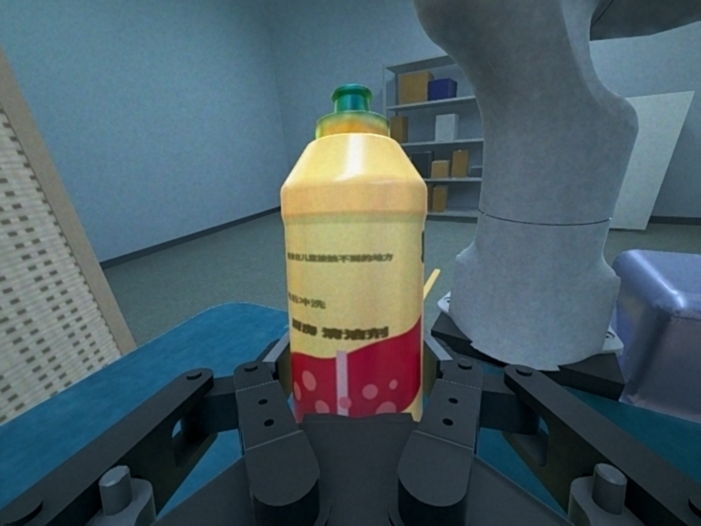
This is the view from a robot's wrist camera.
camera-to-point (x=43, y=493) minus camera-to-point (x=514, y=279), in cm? About -20.7 centimetres
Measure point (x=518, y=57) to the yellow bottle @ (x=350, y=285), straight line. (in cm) About 22.1 centimetres
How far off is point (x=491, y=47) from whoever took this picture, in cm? About 20.4 centimetres
